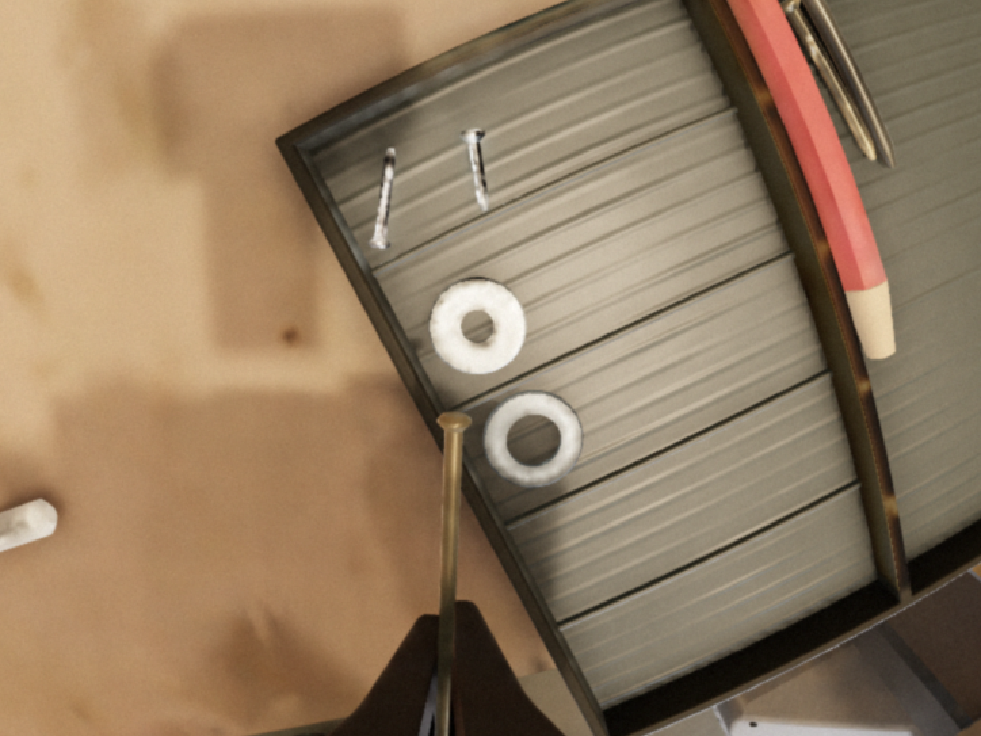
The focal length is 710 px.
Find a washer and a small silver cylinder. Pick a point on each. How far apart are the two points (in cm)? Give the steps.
Washer: pixel (506, 336), depth ≈ 13.4 cm
Small silver cylinder: pixel (44, 514), depth ≈ 14.6 cm
Gap in the image plane ≈ 11.1 cm
Depth gap = 14.6 - 13.4 = 1.2 cm
Total distance = √(gap in the image plane² + depth gap²) = √(11.1² + 1.2²) = 11.2 cm
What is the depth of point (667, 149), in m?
0.124
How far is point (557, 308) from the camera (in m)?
0.134
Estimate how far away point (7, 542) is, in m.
0.146
